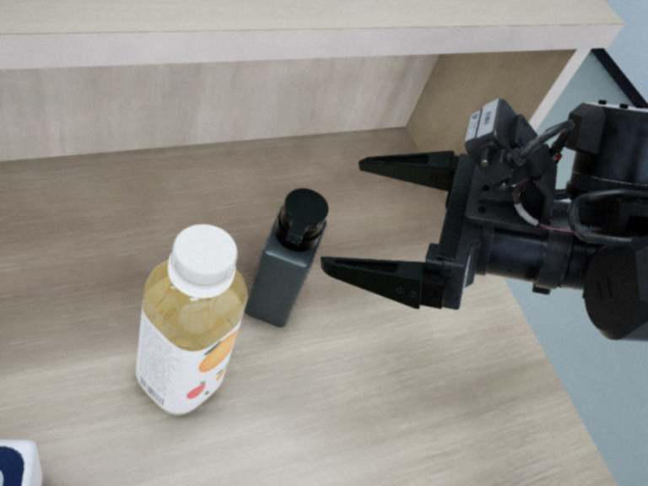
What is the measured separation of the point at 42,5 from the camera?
14.86 inches

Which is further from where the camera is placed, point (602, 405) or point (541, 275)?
point (602, 405)

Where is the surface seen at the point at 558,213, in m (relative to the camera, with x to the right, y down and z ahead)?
(0.156, -0.019, 0.455)

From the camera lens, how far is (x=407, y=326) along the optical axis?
0.646 metres

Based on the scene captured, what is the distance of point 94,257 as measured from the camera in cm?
60.4

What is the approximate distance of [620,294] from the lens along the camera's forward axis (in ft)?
1.218

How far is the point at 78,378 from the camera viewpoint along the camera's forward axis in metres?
0.535

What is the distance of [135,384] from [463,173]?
0.303 metres

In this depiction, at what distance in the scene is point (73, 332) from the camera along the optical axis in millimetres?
557

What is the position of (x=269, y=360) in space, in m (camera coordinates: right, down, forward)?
(-0.047, 0.101, 0.587)

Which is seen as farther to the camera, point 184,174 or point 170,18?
point 184,174

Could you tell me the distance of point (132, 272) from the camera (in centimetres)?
60.5

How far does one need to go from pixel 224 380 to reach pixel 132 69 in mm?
285

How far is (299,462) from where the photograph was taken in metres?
0.540

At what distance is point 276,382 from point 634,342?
1377 millimetres

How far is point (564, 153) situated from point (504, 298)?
1517mm

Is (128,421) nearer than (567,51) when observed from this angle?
Yes
